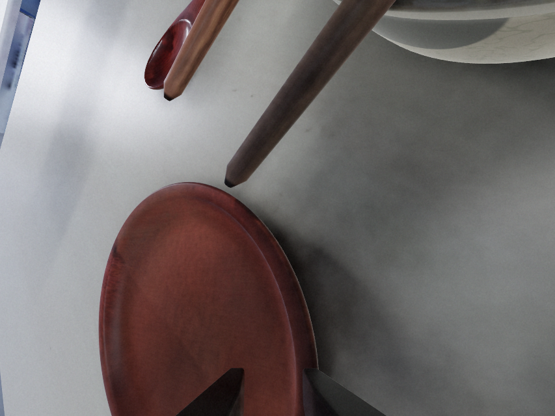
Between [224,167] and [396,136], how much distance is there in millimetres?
82

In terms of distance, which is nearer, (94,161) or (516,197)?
(516,197)

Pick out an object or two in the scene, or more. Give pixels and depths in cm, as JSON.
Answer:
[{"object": "brown wooden utensil", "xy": [339, 33], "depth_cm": 3.3}]

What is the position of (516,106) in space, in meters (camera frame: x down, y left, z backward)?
(-0.030, -0.068, -0.074)

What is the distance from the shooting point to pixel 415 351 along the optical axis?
3.12 inches

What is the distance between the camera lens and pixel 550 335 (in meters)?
0.066

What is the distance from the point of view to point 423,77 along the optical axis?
86 mm

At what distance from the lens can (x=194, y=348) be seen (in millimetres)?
112

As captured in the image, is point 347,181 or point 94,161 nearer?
point 347,181

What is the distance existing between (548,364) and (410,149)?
0.222ft

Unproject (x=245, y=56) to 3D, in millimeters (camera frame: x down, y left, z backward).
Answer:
(-84, 18, -128)

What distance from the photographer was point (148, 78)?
0.152 metres

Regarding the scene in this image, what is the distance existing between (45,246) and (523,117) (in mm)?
402

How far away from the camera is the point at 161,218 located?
0.132 metres

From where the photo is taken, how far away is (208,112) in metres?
0.139

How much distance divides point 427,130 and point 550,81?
0.095 ft

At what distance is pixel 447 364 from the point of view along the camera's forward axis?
75mm

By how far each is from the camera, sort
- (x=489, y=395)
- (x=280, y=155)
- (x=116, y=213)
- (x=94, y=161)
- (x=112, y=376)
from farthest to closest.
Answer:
1. (x=94, y=161)
2. (x=116, y=213)
3. (x=112, y=376)
4. (x=280, y=155)
5. (x=489, y=395)
